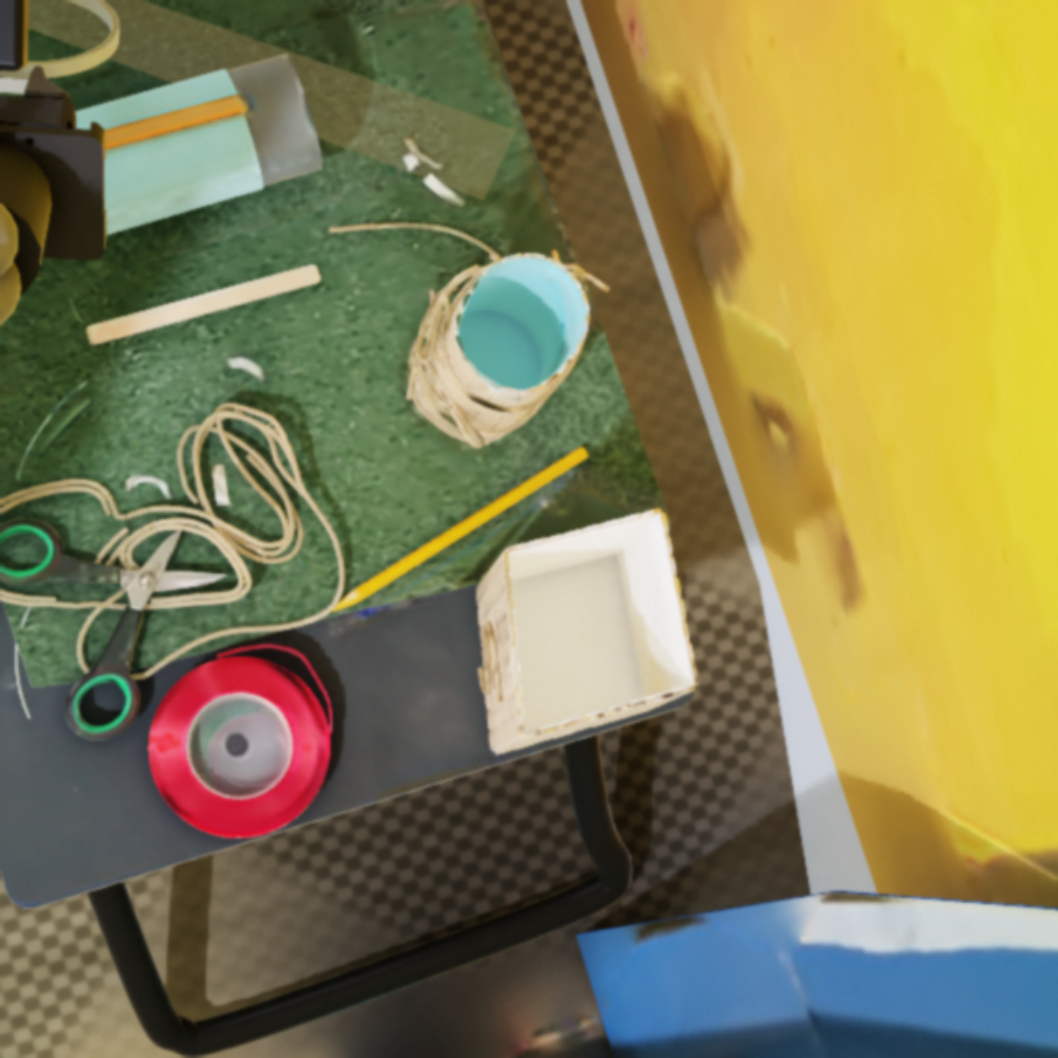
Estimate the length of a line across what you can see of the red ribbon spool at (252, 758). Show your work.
Real size ~ 9.5 cm
Edges: (198, 667), (291, 821)
Size in the image = sqrt((291 - 198)**2 + (821 - 667)**2) = 180 px
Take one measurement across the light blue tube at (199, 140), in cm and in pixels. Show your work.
Real size ~ 6.5 cm
Edges: (182, 81), (217, 201)
Size in the image = sqrt((217 - 182)**2 + (201 - 81)**2) = 125 px
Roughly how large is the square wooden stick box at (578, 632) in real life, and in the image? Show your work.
Real size ~ 9.5 cm
Edges: (553, 535), (601, 723)
Size in the image = sqrt((601 - 553)**2 + (723 - 535)**2) = 194 px
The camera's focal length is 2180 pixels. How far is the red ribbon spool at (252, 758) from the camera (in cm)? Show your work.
Distance = focal length * real size / size in the image = 2180 * 9.5 / 180 = 115.1 cm
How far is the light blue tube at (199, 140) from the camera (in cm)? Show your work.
Distance = focal length * real size / size in the image = 2180 * 6.5 / 125 = 113.4 cm
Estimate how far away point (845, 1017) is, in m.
1.19
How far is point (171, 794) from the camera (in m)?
1.14
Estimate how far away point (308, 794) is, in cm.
114.7
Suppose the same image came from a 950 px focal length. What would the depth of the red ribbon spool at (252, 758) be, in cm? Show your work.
Distance = focal length * real size / size in the image = 950 * 9.5 / 180 = 50.1 cm
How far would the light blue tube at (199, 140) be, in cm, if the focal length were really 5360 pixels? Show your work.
Distance = focal length * real size / size in the image = 5360 * 6.5 / 125 = 278.7 cm
